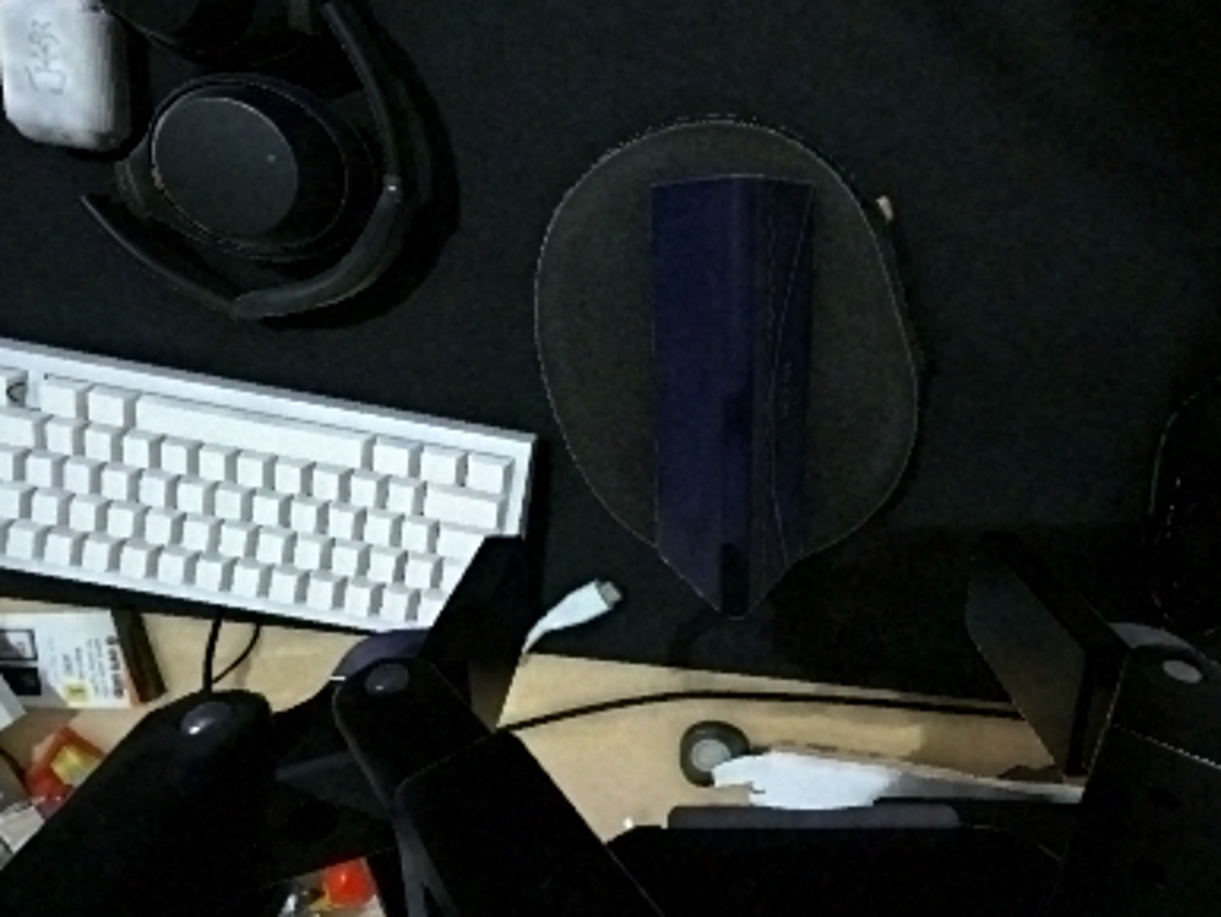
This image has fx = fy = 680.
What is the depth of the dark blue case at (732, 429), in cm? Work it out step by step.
True size ~ 16.2 cm
Edge pixels: (732, 174), (732, 618)
Apparent size = 618 - 174 = 444 px
Distance = focal length * true size / apparent size = 680 * 16.2 / 444 = 24.8 cm
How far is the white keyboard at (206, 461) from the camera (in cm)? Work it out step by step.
True size ~ 11.8 cm
Edge pixels: (183, 597), (221, 379)
Apparent size = sqrt((221 - 183)**2 + (597 - 379)**2) = 221 px
Distance = focal length * true size / apparent size = 680 * 11.8 / 221 = 36.3 cm
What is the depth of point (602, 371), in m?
0.291
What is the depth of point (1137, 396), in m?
0.354
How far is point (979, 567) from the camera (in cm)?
12.7
